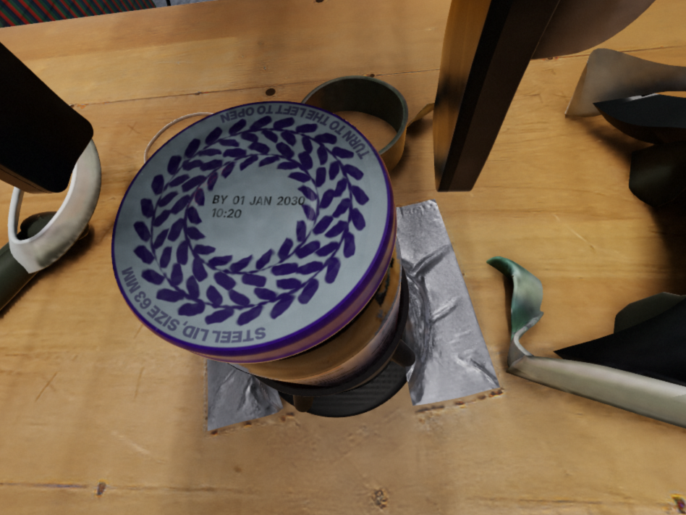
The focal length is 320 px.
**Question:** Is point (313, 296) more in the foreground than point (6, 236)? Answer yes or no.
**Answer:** yes

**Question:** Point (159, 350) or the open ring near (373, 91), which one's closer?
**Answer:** point (159, 350)

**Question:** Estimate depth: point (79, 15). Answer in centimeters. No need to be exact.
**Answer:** 97

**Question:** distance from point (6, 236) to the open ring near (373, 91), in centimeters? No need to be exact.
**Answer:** 31

